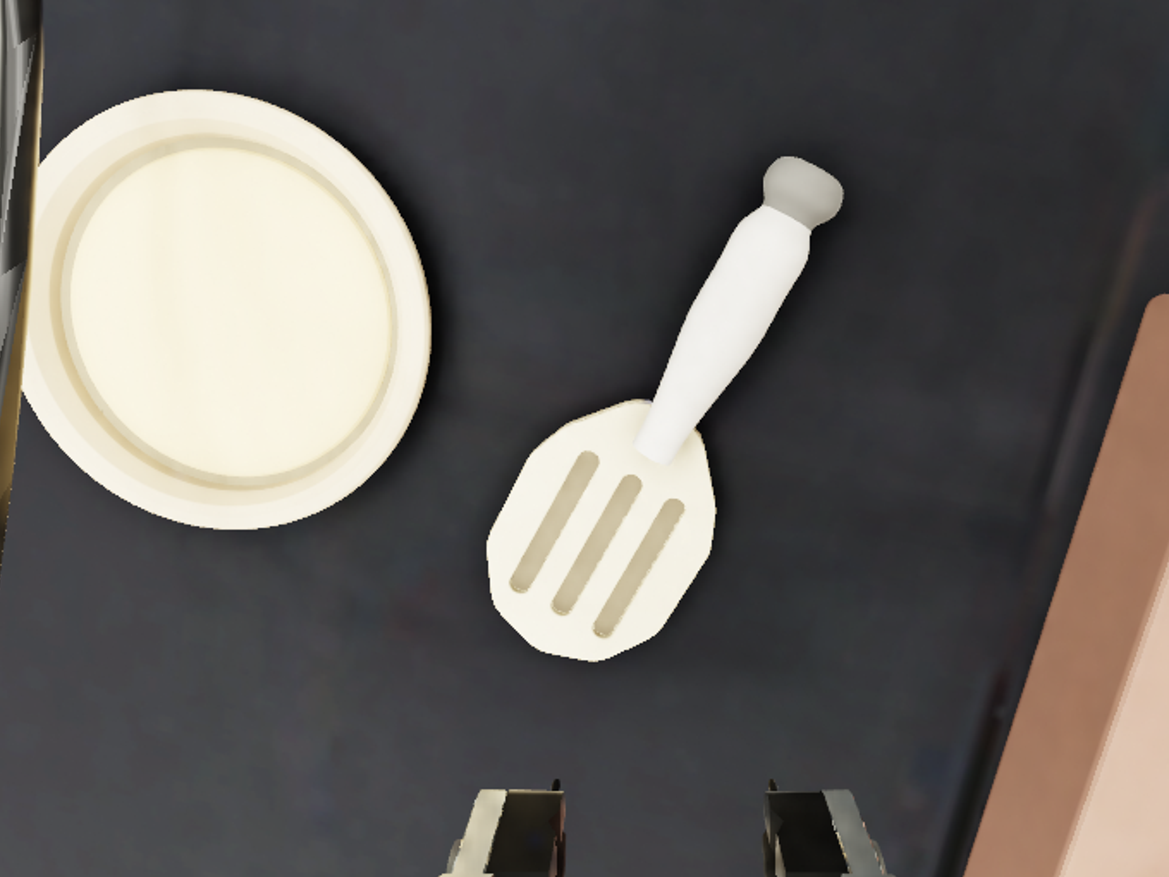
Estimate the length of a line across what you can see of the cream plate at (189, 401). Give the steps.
True size ≈ 12.8 cm
Opposite edges: (214, 527), (246, 96)
Apparent size = √((246 - 214)² + (527 - 96)²) = 432 px
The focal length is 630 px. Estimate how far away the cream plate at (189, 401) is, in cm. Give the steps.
Depth = focal length · true size / apparent size = 630 · 12.8 / 432 = 18.7 cm
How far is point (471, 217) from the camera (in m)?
0.192
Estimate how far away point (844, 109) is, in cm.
18.3
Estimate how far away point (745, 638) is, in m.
0.206
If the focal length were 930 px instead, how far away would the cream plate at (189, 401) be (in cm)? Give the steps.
Depth = focal length · true size / apparent size = 930 · 12.8 / 432 = 27.6 cm
